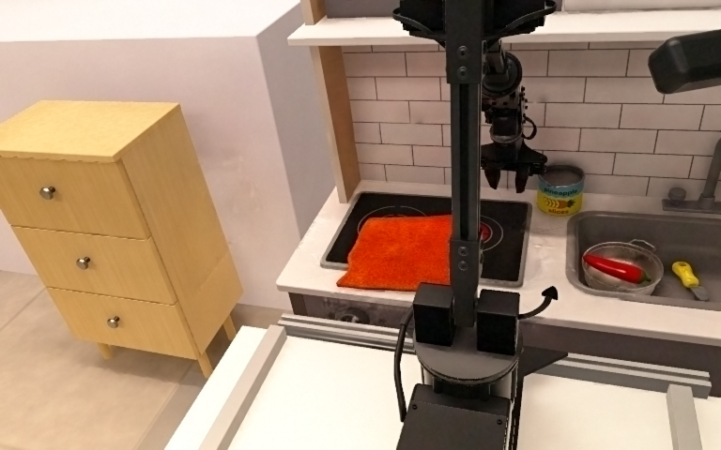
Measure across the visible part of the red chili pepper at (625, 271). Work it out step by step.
True span ≈ 9.0 cm
Endpoints: (583, 258), (651, 280)
Span in the image = √((651 - 583)² + (280 - 258)²) = 71 px
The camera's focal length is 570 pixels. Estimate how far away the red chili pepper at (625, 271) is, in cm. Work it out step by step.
Distance = focal length × true span / span in the image = 570 × 9.0 / 71 = 72.3 cm
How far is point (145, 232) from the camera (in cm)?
106.4
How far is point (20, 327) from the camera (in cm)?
157.2
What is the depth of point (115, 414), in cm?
129.0
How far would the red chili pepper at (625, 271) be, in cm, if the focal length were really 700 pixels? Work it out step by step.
Distance = focal length × true span / span in the image = 700 × 9.0 / 71 = 88.7 cm
